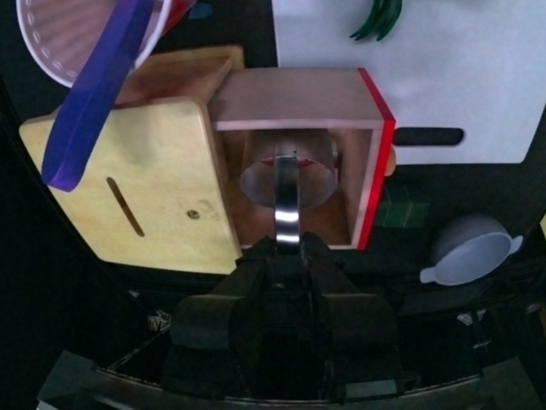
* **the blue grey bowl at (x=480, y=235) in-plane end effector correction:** right: 21.5 cm; down: 7.7 cm
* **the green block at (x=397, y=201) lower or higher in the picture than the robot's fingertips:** higher
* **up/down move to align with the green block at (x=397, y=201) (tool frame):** down: 3.2 cm
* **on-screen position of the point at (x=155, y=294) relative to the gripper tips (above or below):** below
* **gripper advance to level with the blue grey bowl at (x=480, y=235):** 10.9 cm
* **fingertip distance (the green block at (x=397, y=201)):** 15.5 cm
